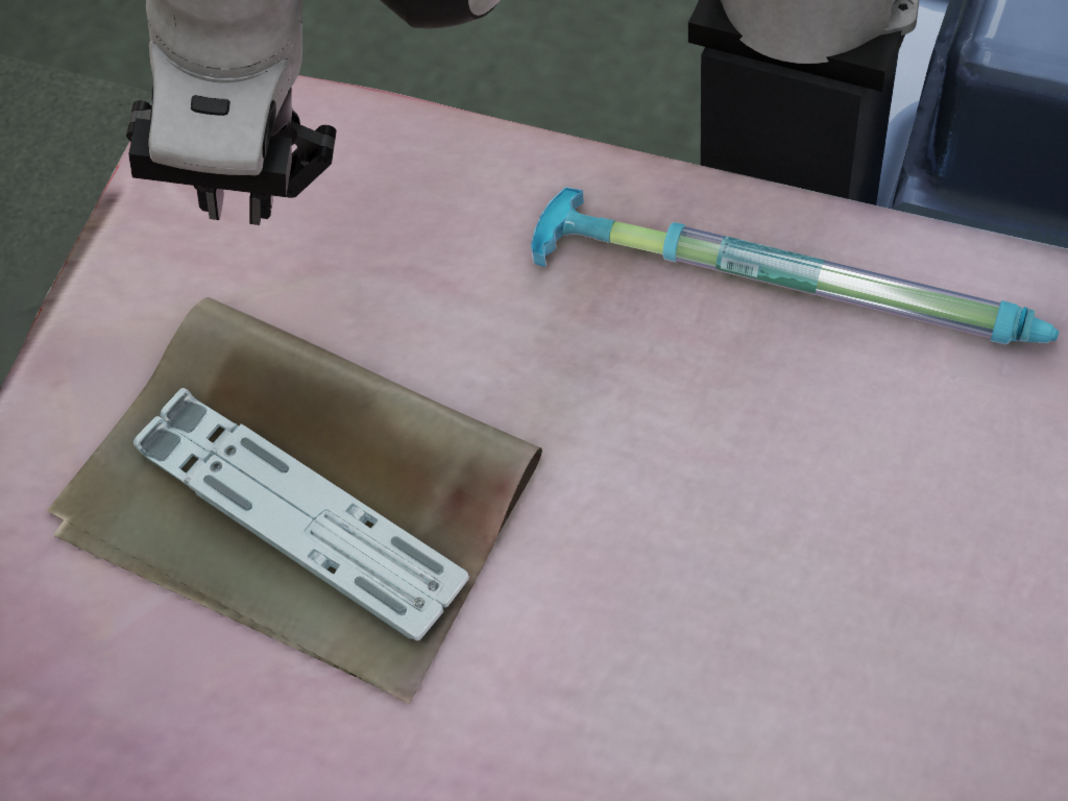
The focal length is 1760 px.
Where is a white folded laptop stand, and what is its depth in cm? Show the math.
Pixel: (378, 559)
Edge pixels: (275, 548), (323, 476)
Span in the image = sqrt((323 - 275)**2 + (548 - 476)**2) = 87 px
Actual span ~ 6.3 cm
Distance from the camera = focal length * actual span / span in the image = 1760 * 6.3 / 87 = 127.4 cm
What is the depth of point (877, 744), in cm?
116.3
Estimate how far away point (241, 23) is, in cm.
95.3
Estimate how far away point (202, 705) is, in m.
1.214
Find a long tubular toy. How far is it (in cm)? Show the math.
Pixel: (553, 225)
Edge pixels: (537, 223), (1015, 304)
Span in the image = sqrt((1015 - 537)**2 + (304 - 223)**2) = 485 px
Actual span ~ 37.1 cm
Distance from the camera = focal length * actual span / span in the image = 1760 * 37.1 / 485 = 134.6 cm
